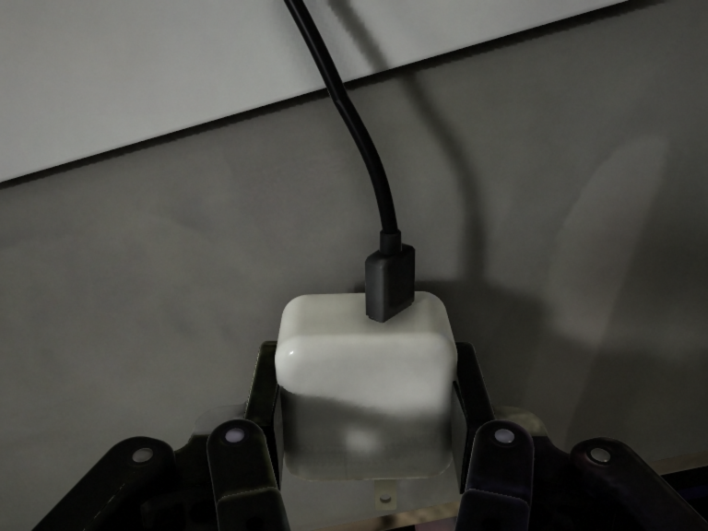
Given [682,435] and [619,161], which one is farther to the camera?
[682,435]

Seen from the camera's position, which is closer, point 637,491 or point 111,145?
point 637,491

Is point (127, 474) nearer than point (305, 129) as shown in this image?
Yes

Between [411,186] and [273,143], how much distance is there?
0.133ft

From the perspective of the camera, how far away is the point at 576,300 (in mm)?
209

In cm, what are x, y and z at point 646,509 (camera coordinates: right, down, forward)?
(5.4, 4.5, 12.4)

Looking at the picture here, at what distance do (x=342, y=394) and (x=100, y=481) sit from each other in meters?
0.06

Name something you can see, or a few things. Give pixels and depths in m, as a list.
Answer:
- black charging cable (373, 165): 0.155 m
- phone charger (389, 429): 0.170 m

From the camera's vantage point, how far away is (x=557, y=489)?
13.8 centimetres

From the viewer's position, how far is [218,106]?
0.570 feet

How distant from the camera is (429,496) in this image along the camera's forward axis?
0.24 metres

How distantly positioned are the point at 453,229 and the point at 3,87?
12.6cm

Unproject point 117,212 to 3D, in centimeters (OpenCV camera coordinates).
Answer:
(-6.8, -1.5, 19.3)

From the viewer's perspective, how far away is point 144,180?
0.19 m

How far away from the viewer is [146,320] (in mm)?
208

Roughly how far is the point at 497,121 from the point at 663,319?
0.281 ft

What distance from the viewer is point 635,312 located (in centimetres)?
21.1

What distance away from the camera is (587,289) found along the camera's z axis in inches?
8.15
